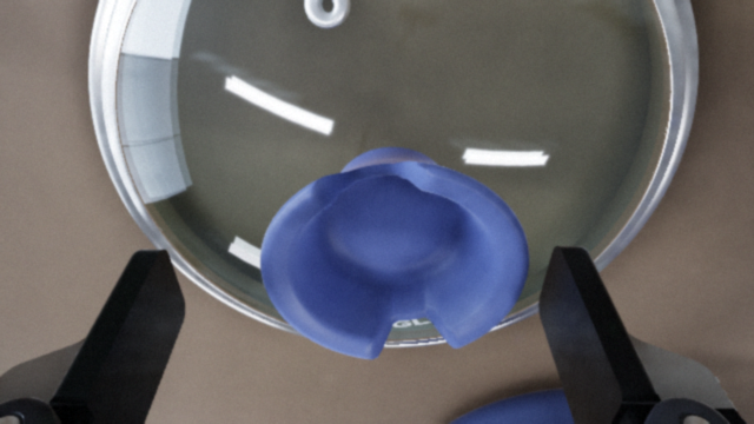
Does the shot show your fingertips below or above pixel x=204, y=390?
above
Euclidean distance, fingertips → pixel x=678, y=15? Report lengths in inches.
3.8 inches
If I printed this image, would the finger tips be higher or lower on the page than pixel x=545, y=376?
higher
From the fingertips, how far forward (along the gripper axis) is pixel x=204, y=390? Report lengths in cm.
4.5 centimetres
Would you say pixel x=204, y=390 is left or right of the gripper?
left
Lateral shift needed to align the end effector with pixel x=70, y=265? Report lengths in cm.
left: 11.5 centimetres
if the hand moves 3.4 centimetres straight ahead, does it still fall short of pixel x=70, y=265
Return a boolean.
true
